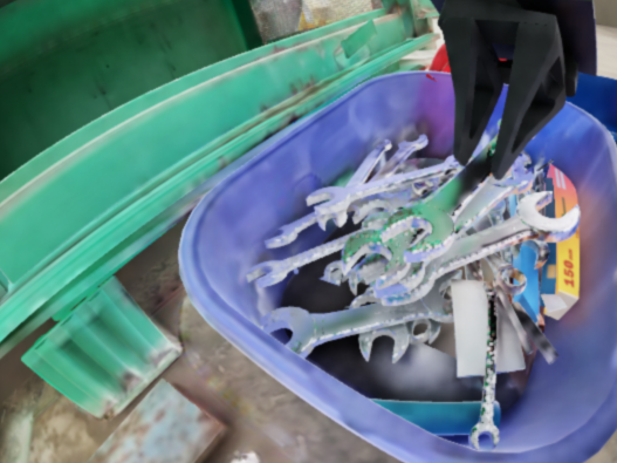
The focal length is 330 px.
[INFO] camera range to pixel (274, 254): 0.226 m.
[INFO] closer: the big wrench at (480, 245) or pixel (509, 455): Pixel (509, 455).
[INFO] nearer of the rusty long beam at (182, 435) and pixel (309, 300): The rusty long beam at (182, 435).
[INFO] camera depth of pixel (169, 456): 0.138 m.
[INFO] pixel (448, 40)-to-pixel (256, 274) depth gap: 0.053 m.
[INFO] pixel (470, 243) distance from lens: 0.171 m.
